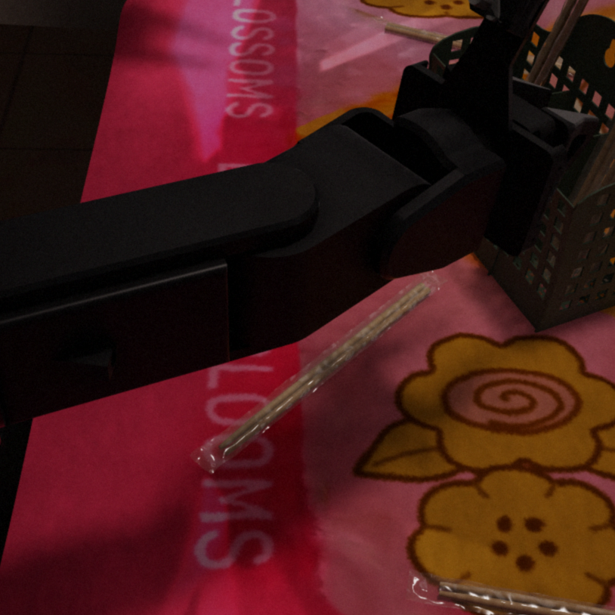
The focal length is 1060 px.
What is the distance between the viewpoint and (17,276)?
417 mm

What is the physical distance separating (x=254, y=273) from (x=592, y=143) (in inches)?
13.44

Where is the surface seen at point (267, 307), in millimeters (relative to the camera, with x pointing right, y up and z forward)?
(-18, 0, 469)

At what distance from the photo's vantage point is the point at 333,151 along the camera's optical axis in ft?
1.63

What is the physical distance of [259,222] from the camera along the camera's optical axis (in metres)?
0.44

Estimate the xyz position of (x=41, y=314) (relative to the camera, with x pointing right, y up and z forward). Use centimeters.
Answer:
(-10.3, -0.3, 41.7)

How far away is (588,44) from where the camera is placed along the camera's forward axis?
0.71 m

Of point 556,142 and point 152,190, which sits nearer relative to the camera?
point 152,190

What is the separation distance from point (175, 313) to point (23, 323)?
62mm

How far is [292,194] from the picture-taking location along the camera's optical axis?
18.00 inches

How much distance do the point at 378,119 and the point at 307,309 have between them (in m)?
0.11

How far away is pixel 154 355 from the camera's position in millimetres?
458

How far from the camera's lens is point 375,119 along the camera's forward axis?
0.53 metres

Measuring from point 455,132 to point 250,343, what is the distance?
0.473ft

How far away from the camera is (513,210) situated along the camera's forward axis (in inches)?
21.61

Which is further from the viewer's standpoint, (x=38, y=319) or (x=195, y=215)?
(x=195, y=215)

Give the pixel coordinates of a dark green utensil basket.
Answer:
[593,63]

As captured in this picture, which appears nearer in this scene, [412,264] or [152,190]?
[152,190]
